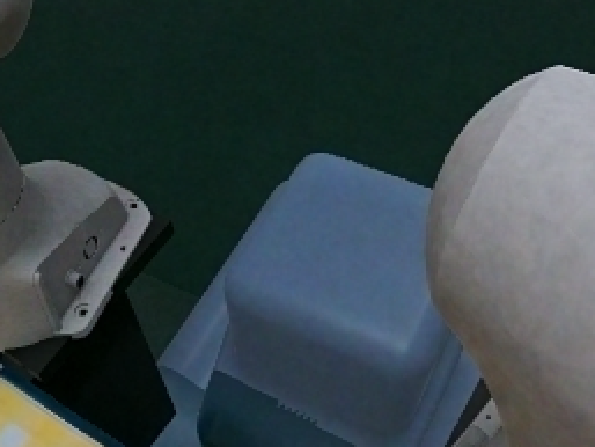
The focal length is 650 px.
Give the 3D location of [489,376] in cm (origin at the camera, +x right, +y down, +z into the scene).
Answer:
(6.3, 4.6, 19.8)

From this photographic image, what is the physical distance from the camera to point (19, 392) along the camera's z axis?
0.54 m

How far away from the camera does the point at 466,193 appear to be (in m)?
0.18

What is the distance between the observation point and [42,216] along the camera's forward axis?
513 millimetres

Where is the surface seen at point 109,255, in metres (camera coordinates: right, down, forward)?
(-0.181, 0.030, 0.607)

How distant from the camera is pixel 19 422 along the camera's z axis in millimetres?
516

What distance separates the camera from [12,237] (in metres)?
0.48

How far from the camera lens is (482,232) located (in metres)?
0.17

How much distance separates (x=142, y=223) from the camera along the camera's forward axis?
0.63 metres

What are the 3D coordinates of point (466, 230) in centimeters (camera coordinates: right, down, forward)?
(4.7, 0.1, 17.7)

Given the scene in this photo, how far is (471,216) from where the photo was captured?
0.17 metres

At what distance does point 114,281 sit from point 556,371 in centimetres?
49.1

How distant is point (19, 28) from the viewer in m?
0.35
